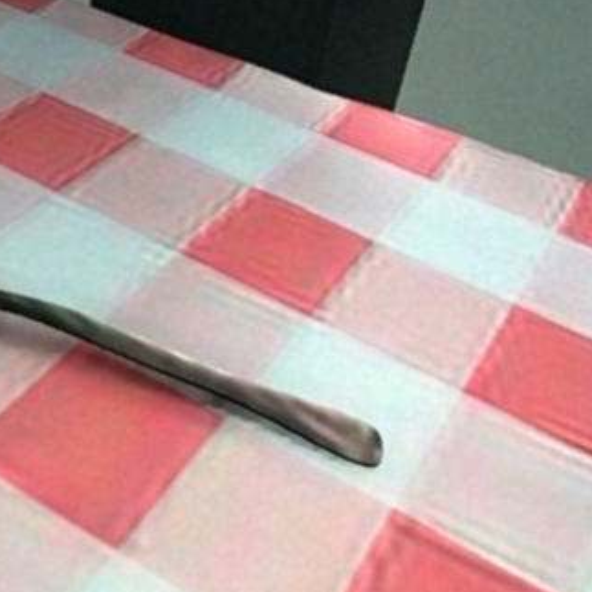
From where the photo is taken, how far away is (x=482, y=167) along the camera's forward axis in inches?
11.45

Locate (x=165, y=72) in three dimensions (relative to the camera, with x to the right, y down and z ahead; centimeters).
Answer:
(-4.5, -7.7, 30.4)

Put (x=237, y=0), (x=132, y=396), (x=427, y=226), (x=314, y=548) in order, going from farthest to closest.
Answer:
(x=237, y=0)
(x=427, y=226)
(x=132, y=396)
(x=314, y=548)

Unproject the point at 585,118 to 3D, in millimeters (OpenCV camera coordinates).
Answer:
(579, -358, 1861)

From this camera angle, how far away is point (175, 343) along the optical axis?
20.6 centimetres

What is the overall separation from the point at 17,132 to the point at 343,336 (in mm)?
119

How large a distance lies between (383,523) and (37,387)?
0.256 feet

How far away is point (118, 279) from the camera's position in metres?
0.22

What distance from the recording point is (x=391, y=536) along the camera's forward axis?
0.18 meters

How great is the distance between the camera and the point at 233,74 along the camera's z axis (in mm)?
311

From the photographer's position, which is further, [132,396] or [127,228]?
[127,228]

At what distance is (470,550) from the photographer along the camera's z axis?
0.18 m

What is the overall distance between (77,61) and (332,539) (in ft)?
0.65

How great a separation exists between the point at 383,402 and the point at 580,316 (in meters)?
0.07

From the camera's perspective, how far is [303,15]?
423 millimetres

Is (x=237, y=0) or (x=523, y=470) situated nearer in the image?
(x=523, y=470)

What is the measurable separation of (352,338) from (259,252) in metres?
0.04

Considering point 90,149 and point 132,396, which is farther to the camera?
point 90,149

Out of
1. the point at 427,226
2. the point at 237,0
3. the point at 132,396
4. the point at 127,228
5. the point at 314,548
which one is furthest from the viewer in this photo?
the point at 237,0

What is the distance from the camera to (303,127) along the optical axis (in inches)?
11.47

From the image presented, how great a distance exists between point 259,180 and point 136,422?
0.333ft

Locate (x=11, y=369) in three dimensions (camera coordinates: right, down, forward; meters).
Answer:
(-0.062, 0.016, 0.190)

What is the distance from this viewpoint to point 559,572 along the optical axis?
17.8 cm
